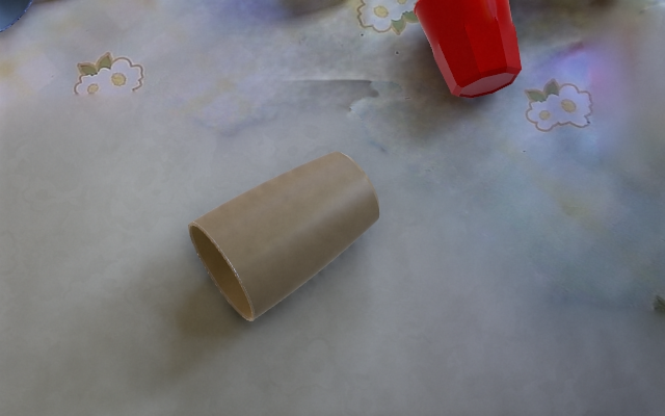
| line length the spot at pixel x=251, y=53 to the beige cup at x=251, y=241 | 7 inches |
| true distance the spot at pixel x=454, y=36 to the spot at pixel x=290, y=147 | 5 inches |
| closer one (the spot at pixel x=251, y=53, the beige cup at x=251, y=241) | the beige cup at x=251, y=241 |
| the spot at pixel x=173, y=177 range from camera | 27 inches |
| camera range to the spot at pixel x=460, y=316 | 25 inches |
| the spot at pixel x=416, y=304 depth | 26 inches |
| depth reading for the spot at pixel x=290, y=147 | 27 inches |
